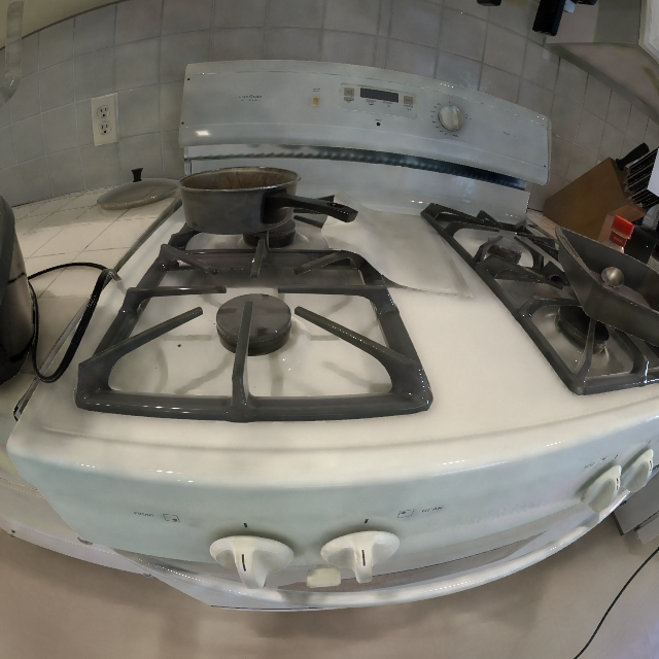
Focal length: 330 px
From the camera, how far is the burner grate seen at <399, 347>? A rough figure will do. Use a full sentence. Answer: The burner grate seen at <399, 347> sits 10 inches from the camera.
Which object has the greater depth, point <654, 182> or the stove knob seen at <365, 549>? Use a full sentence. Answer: Of point <654, 182> and the stove knob seen at <365, 549>, the one with the larger depth is point <654, 182>.
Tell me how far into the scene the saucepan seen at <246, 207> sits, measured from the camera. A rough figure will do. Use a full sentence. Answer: The photo places the saucepan seen at <246, 207> at a depth of 14 inches.
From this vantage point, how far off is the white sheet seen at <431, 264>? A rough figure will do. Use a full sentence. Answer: The white sheet seen at <431, 264> sits 16 inches from the camera.
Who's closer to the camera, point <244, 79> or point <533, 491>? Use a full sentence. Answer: Of point <244, 79> and point <533, 491>, the lower depth value goes to point <533, 491>.
